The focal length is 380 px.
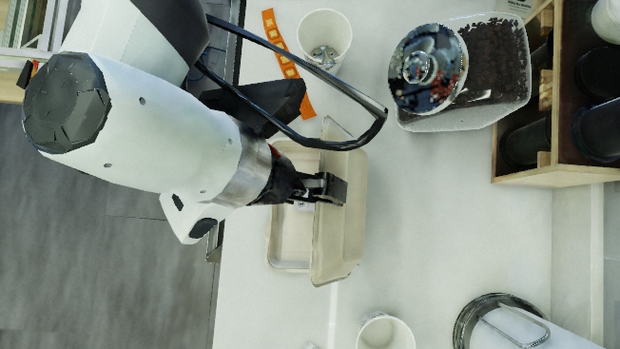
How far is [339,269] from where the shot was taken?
54.2cm

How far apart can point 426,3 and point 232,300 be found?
2.150 feet

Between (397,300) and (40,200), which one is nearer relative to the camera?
(397,300)

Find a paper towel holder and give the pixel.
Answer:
(466, 317)

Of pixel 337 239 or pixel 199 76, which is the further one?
pixel 199 76

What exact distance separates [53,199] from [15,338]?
0.54 m

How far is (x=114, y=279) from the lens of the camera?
1.54m

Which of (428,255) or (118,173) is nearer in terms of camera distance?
(118,173)

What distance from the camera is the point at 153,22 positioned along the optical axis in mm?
320

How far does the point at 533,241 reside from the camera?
672 mm

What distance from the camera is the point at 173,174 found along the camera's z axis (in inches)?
11.52

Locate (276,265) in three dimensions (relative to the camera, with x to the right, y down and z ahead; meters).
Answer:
(-0.057, 0.156, 0.657)

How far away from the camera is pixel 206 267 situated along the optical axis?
153.8 centimetres

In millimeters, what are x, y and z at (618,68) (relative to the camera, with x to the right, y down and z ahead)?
(411, -141, 489)

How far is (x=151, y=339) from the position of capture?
1514 mm

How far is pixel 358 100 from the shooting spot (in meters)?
0.32

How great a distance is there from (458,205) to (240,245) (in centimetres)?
40.0

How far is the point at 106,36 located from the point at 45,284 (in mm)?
1601

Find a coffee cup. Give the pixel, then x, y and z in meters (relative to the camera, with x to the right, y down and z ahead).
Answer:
(392,348), at (0.137, 0.289, 0.626)
